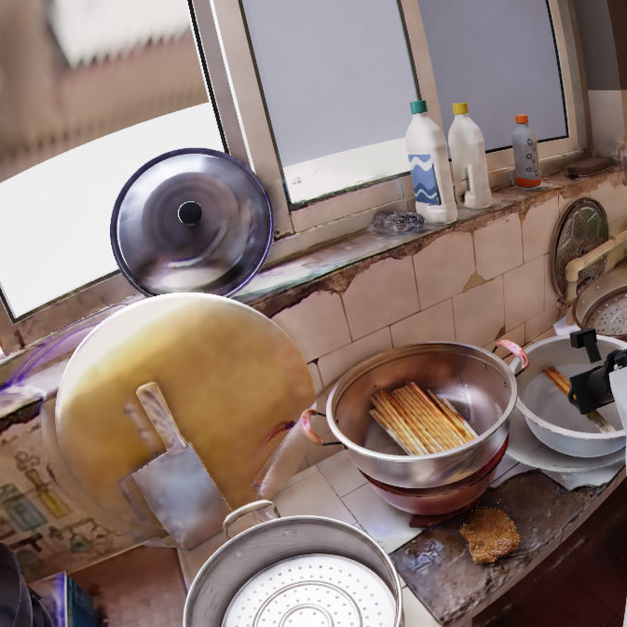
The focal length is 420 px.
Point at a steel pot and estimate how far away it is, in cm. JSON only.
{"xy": [484, 394], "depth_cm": 71.1}
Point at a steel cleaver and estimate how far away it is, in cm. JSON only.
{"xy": [185, 499], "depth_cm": 62.6}
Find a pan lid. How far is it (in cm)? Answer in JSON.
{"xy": [222, 236], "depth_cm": 62.5}
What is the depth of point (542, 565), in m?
1.171
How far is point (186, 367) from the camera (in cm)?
58.1
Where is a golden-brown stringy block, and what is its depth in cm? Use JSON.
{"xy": [492, 541], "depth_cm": 53.7}
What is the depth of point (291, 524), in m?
0.586
